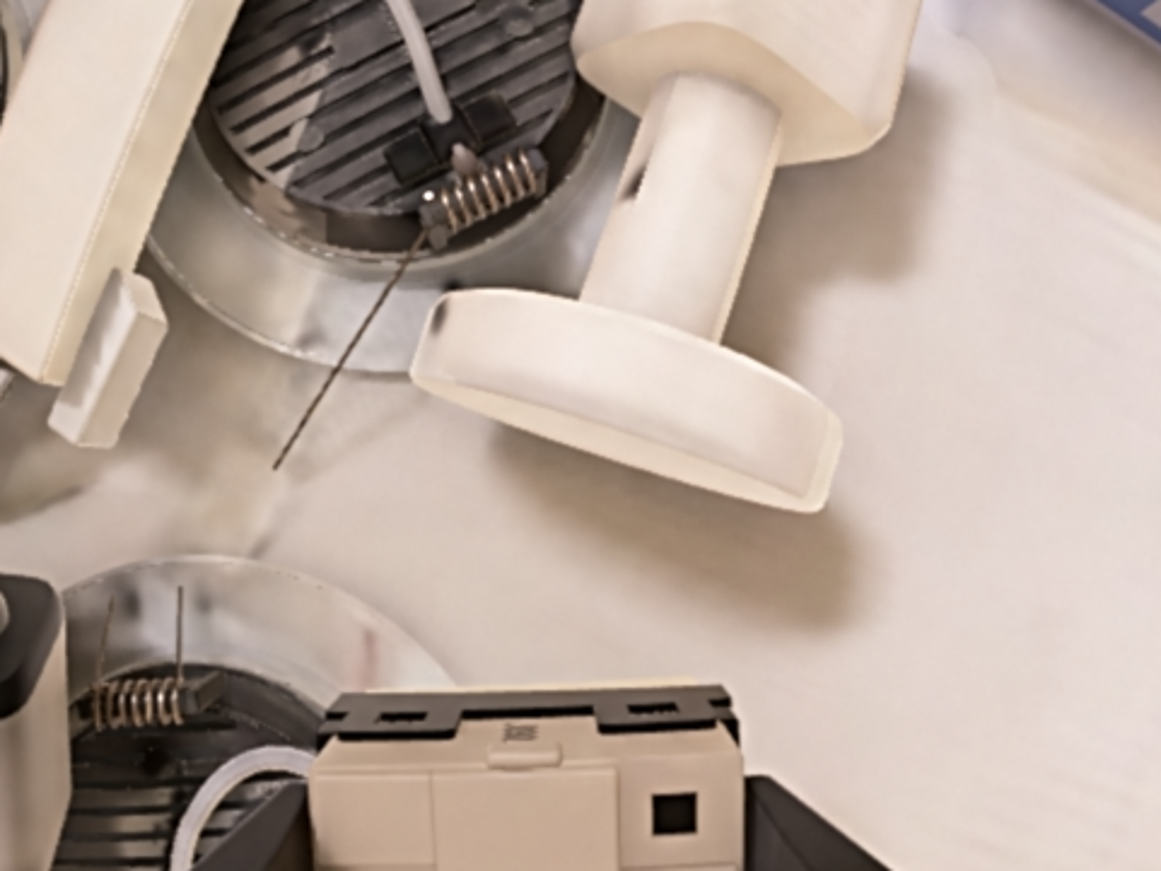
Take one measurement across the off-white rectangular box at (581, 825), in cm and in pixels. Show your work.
True size ≈ 4.0 cm
Opposite edges: (311, 838), (743, 818)
Size in pixels = √((743 - 311)² + (838 - 818)²) = 432 px
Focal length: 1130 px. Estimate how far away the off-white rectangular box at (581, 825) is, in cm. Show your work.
Depth = focal length × true size / size in pixels = 1130 × 4.0 / 432 = 10.5 cm
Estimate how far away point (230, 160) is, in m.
0.19
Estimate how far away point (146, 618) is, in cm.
21.0
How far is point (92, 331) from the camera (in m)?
0.17
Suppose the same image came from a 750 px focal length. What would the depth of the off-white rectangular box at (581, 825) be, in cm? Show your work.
Depth = focal length × true size / size in pixels = 750 × 4.0 / 432 = 6.9 cm
